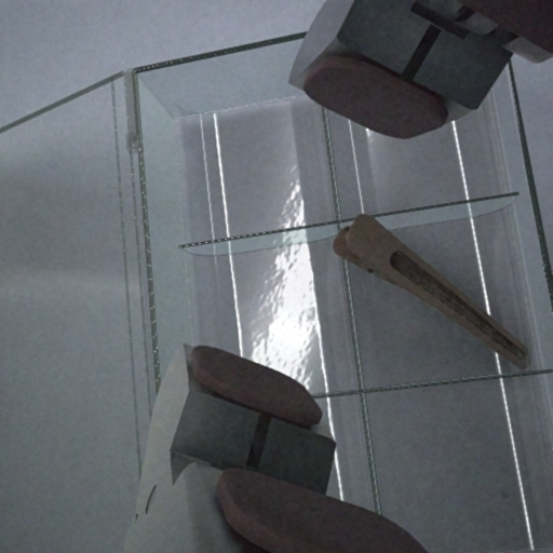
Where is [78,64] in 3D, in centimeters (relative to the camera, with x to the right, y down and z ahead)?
(-8.6, -9.2, 27.1)

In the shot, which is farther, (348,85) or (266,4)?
(266,4)

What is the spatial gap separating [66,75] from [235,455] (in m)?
0.211

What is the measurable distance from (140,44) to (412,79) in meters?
0.175

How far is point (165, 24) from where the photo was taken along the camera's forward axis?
0.266 m

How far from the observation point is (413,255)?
0.203 metres

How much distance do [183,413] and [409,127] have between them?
82 mm

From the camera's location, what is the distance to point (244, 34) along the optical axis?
25.9 centimetres

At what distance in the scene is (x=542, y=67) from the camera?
0.234m

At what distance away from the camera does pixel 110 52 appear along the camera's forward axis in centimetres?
26.9

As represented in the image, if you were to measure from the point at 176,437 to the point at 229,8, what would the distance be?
0.202 metres

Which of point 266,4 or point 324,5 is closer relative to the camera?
point 324,5

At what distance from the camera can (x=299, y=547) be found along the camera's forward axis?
70 millimetres

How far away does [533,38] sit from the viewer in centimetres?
9.0

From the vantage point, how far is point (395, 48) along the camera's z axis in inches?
4.81

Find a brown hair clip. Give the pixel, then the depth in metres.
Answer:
(415, 272), 0.207 metres

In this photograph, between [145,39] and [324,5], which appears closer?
[324,5]

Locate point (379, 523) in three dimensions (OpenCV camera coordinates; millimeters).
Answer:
(15, 35, 89)
